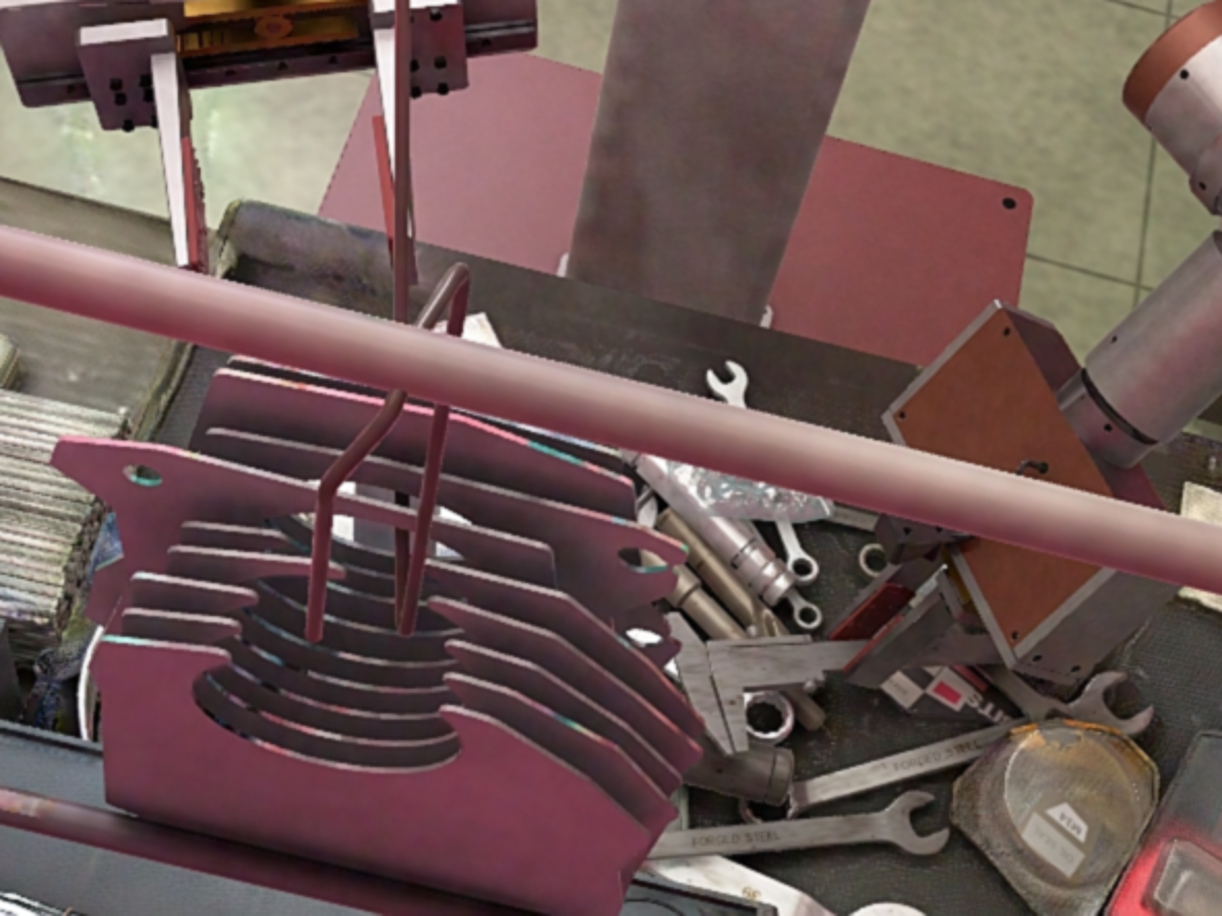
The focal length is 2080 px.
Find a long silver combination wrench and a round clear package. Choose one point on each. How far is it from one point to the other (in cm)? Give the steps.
Long silver combination wrench: pixel (807, 799), depth: about 97.7 cm
Round clear package: pixel (1020, 805), depth: about 97.2 cm
Difference across the image: about 9.9 cm
Depth difference = 97.7 - 97.2 = 0.5 cm
Total distance = sqrt(difference across the image^2 + depth difference^2) = sqrt(9.9^2 + 0.5^2) = 9.9 cm
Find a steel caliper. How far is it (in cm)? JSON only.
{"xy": [704, 683], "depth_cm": 94.1}
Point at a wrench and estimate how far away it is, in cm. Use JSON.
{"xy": [1005, 685], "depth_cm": 101.9}
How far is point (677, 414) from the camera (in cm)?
27.1
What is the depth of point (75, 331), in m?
1.063
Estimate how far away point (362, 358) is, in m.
0.268
